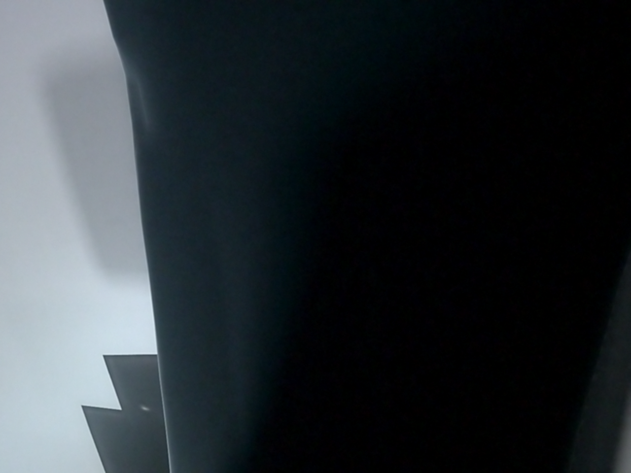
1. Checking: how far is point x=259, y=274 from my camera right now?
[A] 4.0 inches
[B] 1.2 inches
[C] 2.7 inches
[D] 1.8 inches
[C]
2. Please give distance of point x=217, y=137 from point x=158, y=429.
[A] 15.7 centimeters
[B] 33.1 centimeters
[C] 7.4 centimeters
[A]
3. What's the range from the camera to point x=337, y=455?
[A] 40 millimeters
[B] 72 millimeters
[B]
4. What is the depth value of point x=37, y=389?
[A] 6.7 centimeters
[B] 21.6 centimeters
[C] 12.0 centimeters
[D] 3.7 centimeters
[B]
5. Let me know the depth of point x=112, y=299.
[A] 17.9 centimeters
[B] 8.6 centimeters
[A]
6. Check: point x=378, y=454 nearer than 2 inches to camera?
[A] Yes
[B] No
[B]
